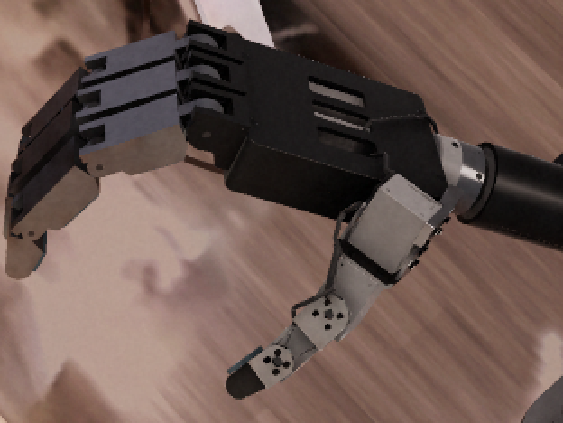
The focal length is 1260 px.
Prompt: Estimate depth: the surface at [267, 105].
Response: 0.681 m

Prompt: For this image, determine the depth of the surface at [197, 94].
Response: 0.659 m

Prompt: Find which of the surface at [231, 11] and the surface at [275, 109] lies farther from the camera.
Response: The surface at [231, 11]

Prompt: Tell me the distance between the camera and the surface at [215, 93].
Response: 0.661 m

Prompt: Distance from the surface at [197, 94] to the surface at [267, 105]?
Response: 0.043 m

